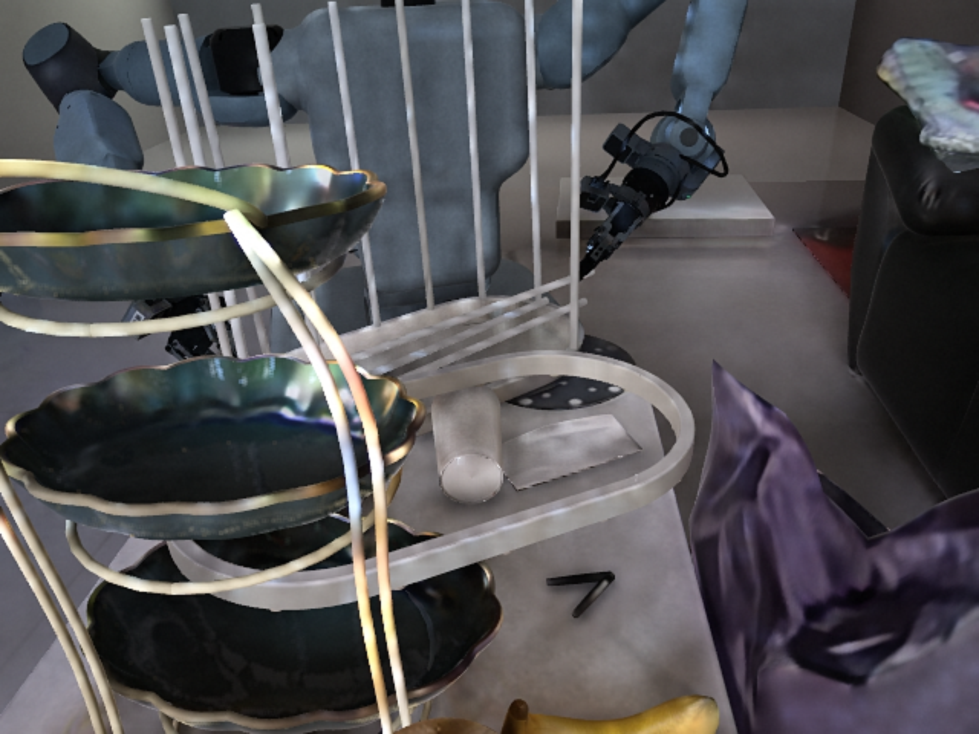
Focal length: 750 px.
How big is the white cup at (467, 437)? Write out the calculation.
Physical size ≈ 11.7 cm
Endpoints: (463, 388), (473, 504)
Size in pixels = sqrt((473 - 463)^2 + (504 - 388)^2) = 116 px
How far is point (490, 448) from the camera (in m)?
0.684
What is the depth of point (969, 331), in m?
1.156
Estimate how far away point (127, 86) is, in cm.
104.1
